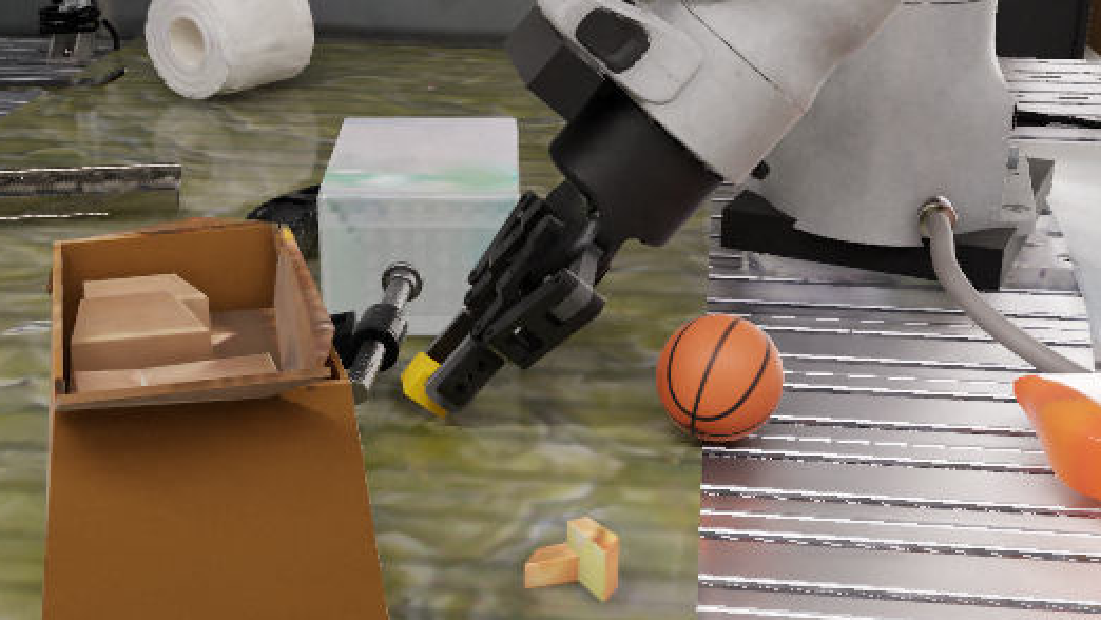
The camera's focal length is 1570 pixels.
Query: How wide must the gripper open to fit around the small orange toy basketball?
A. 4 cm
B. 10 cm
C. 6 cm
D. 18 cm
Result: C
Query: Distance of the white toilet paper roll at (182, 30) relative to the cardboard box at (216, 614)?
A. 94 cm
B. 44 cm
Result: A
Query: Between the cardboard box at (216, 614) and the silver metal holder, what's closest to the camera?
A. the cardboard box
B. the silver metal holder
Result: A
